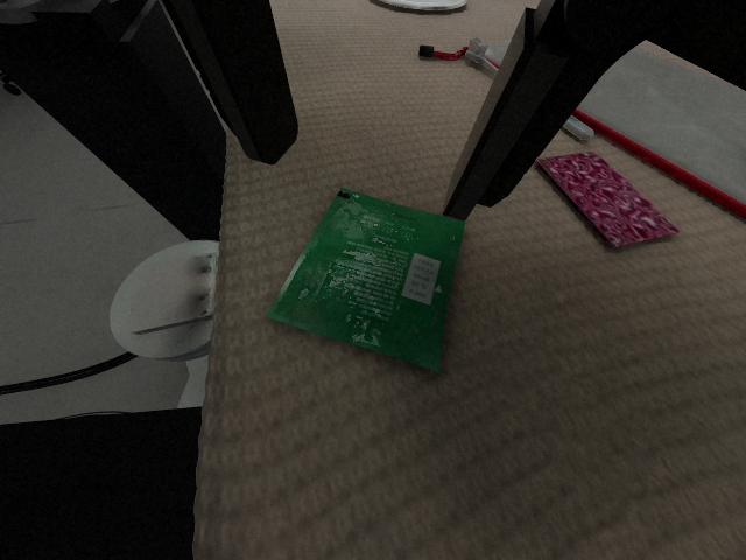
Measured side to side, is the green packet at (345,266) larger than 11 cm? No.
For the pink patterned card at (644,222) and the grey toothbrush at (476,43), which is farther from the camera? That would be the grey toothbrush.
